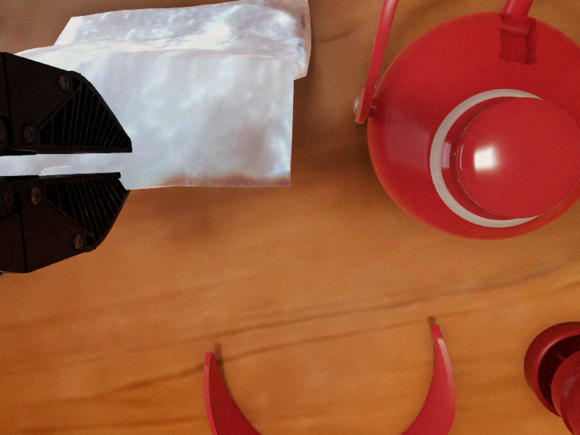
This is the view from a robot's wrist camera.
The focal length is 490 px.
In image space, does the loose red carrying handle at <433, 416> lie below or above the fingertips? Below
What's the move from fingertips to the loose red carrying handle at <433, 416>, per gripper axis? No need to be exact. Right: 15 centimetres, down: 16 centimetres, forward: 11 centimetres
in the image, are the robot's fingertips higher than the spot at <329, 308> Yes
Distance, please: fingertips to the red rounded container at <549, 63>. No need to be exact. 22 centimetres
